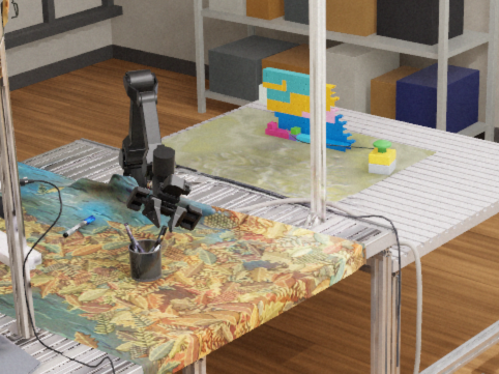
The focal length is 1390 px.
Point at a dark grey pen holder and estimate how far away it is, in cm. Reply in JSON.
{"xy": [148, 261], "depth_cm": 342.0}
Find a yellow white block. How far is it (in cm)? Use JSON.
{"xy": [383, 157], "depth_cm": 428.6}
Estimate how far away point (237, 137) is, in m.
4.710
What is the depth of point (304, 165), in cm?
442.4
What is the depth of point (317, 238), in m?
3.610
